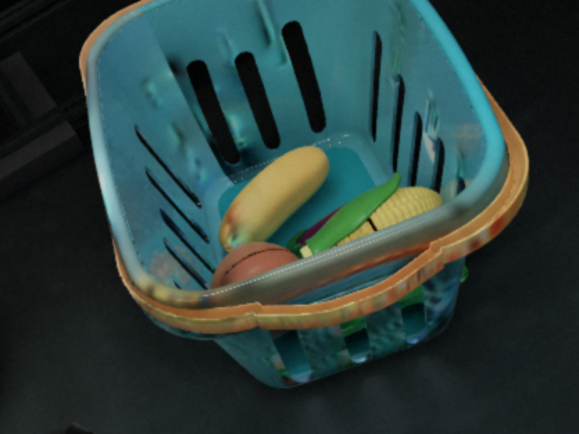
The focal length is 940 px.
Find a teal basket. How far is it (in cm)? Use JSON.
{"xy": [115, 77], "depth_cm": 55.8}
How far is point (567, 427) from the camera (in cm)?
45.1
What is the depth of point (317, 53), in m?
0.583
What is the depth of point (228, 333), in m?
0.416
